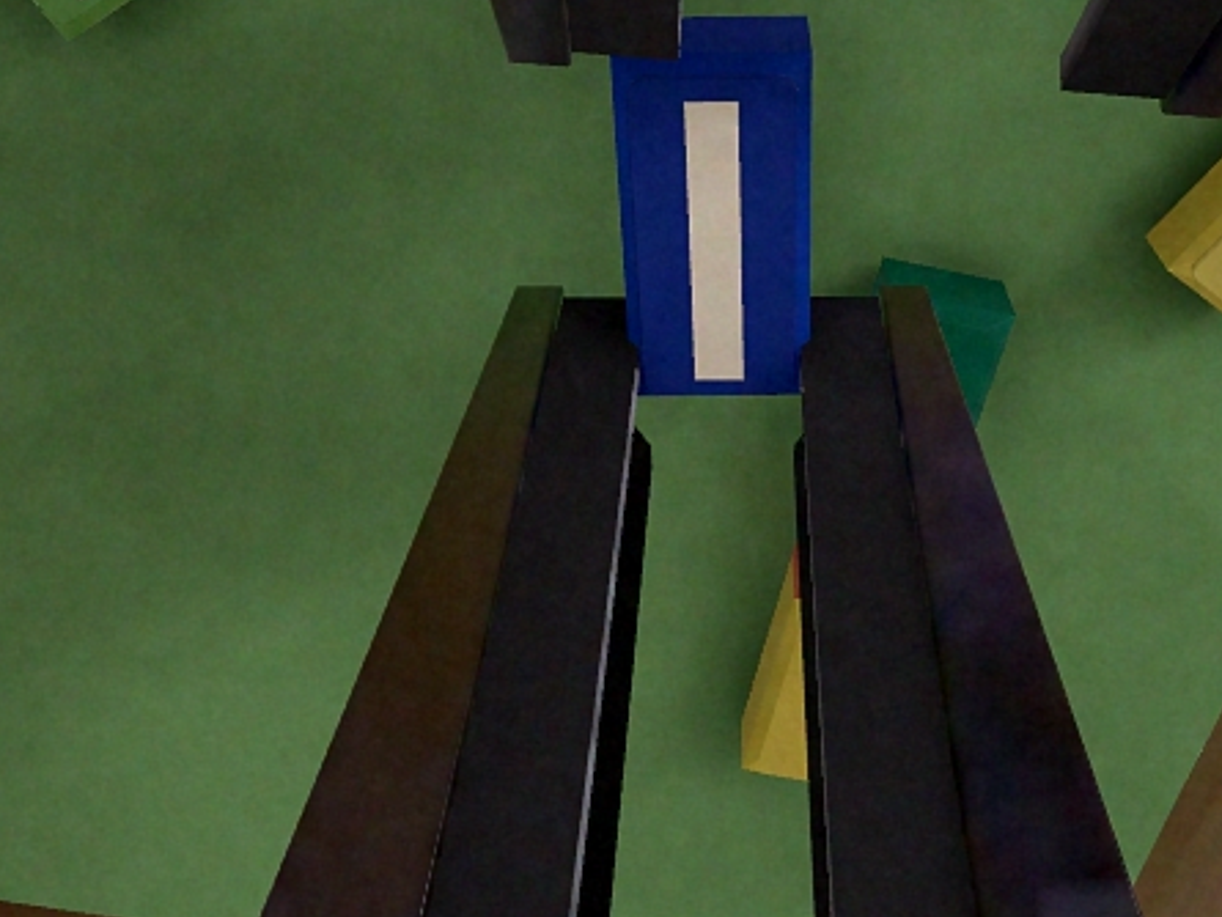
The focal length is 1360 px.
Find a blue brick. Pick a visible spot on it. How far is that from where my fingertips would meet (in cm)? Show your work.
Where the fingertips would meet: at (721, 396), depth: about 12.9 cm
Blue brick: at (729, 322), depth: about 11.6 cm
Forward = object depth - fingertip depth = 11.6 - 12.9 = -1.3 cm
Right of the fingertips: about 0.1 cm
Down from the fingertips: about -0.7 cm
Distance = sqrt(forward^2 + right^2 + down^2) = sqrt((-1.3)^2 + 0.1^2 + (-0.7)^2) = 1.5 cm
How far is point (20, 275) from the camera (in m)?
0.17
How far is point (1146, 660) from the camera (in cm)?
20.2
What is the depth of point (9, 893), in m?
0.22
